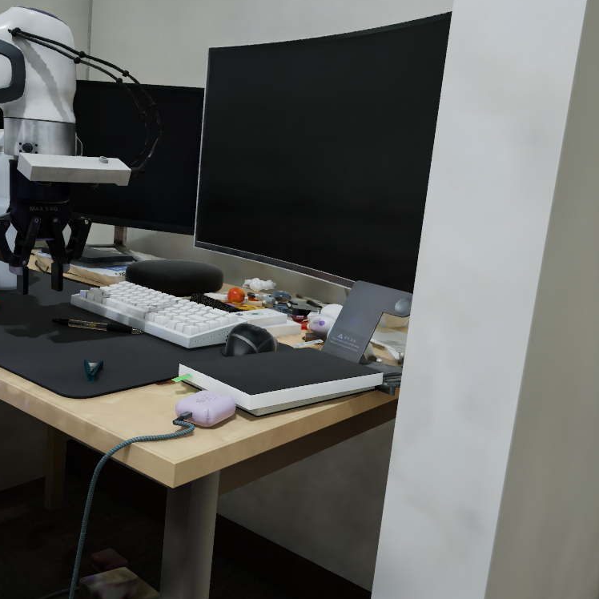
Tell me the distance between the camera and the white keyboard @ <166, 320>. Report lengths in m.
Answer:
1.02 m
How far does the blue braided cable @ <185, 414> lie from the point of view of this shot (m)?
Answer:
0.69 m
Which one is deeper in the image, the pen @ <82, 323> or the black notebook @ <225, 375>?
Answer:
The pen
Can you estimate how far the pen @ <82, 323> is from the white keyboard @ <166, 320> (m)?
Answer:
0.13 m
Which sits in front relative to the camera, the point at <292, 171> or the point at <15, 438>?
Answer:
The point at <292, 171>
camera to the point at <38, 115> distance pls
Report lengths in m.
Answer:
0.84 m
Distance between the blue braided cable @ <185, 414> and the black notebook @ <225, 375> please
Report lengths in m.
Answer:
0.10 m
